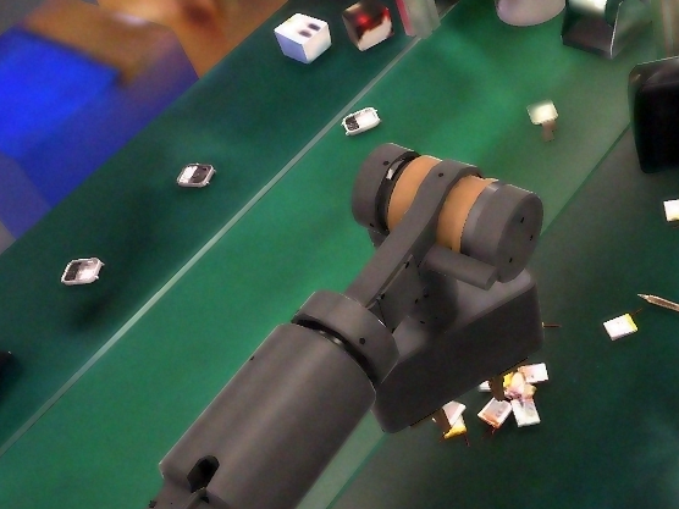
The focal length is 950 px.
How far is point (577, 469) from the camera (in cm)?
85.5
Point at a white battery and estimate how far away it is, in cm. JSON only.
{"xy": [611, 326], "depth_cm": 94.4}
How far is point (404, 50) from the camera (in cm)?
133.9
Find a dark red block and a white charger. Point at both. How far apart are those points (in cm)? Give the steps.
Dark red block: at (371, 15), depth ~ 133.3 cm
White charger: at (312, 34), depth ~ 134.3 cm
Difference across the image ~ 8.9 cm
Depth difference = 134.3 - 133.3 = 1.0 cm
Total distance = sqrt(difference across the image**2 + depth difference**2) = sqrt(8.9**2 + 1.0**2) = 9.0 cm
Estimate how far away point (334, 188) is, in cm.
118.0
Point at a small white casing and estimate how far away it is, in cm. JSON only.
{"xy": [362, 121], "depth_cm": 124.8}
